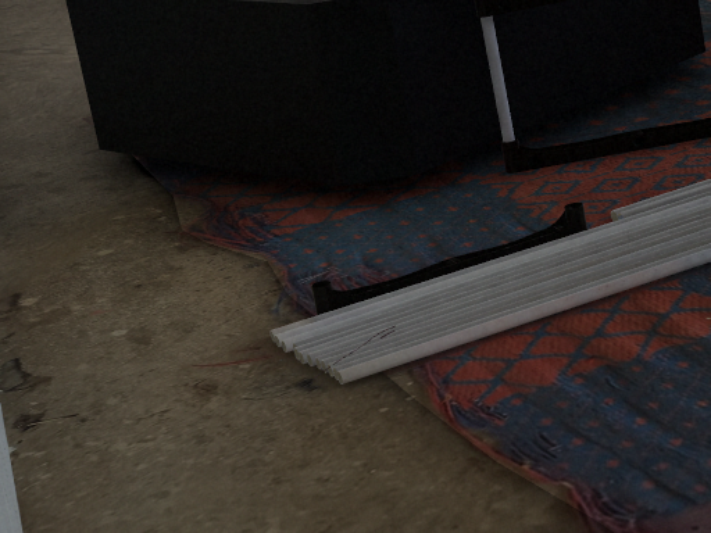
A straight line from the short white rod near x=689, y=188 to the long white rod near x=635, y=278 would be 0.26 m long.
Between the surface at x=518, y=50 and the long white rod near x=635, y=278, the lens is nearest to the long white rod near x=635, y=278.
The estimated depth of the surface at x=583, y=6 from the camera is 2.78 m.
